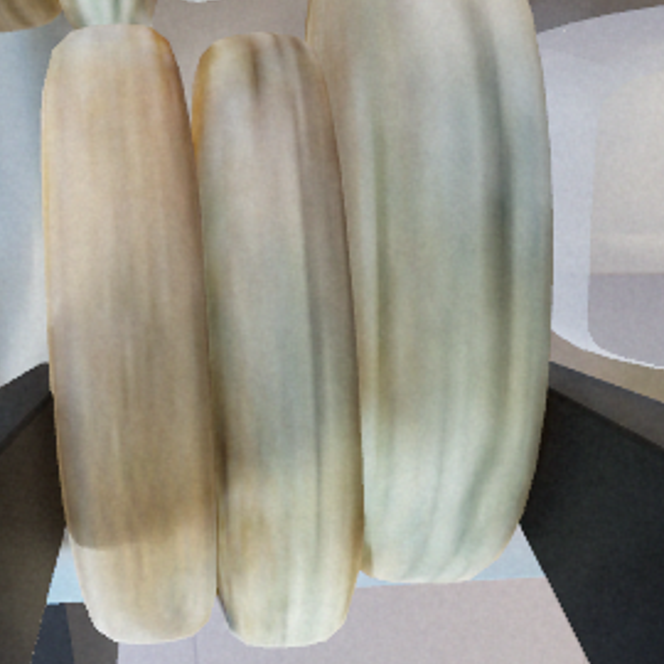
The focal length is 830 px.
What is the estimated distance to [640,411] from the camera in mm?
90

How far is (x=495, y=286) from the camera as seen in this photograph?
8.8 centimetres

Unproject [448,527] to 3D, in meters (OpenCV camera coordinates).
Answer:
(0.013, 0.023, 0.101)

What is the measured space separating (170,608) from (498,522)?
0.041 metres

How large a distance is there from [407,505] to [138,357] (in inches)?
1.39

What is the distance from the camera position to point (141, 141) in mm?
94

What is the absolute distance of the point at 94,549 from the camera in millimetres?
95

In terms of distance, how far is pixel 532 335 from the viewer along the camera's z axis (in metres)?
0.091

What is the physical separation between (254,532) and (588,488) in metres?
0.036

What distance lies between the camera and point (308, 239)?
0.310 feet

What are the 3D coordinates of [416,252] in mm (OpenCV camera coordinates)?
(8, -8, 87)

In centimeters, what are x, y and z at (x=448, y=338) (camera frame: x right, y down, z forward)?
(1.1, 0.1, 8.9)

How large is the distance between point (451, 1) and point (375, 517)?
59 millimetres

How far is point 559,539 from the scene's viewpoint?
9.8 centimetres

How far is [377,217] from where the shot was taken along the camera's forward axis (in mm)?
88

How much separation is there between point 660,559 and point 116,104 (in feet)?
0.243

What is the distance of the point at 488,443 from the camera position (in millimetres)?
94
